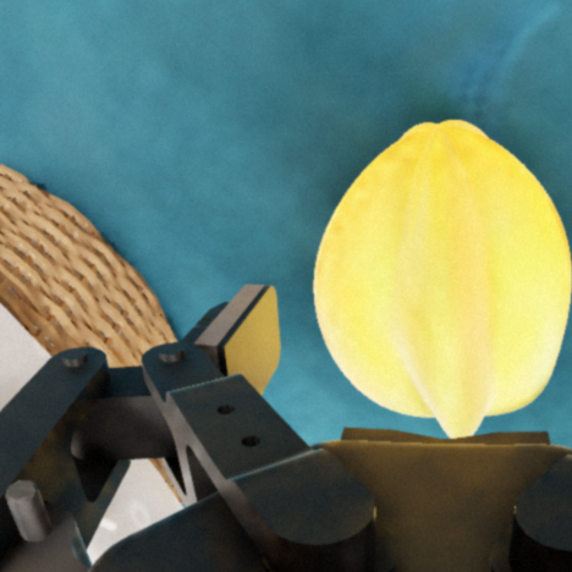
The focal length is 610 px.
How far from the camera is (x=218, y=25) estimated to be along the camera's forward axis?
16.8 centimetres

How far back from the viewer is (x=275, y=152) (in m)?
0.188

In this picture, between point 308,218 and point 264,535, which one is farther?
point 308,218

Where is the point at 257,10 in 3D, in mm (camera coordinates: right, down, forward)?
(-11, -78, 163)

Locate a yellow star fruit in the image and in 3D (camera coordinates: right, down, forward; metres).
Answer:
(399, 314), at (0.028, 0.007, 0.150)

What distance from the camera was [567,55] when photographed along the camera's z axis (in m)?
0.148

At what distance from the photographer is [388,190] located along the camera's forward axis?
0.144m

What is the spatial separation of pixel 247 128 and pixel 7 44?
0.094m

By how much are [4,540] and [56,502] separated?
0.016 metres

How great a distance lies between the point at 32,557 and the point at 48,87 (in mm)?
165

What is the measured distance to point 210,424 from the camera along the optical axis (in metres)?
0.083

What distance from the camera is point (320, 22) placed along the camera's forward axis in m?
0.161

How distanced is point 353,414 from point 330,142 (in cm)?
11.8

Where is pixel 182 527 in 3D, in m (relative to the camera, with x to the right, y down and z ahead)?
(-0.014, 0.030, 0.072)

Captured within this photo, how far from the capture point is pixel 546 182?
0.563 feet

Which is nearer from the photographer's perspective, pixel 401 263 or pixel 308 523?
pixel 308 523

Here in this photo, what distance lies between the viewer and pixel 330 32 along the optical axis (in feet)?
0.531
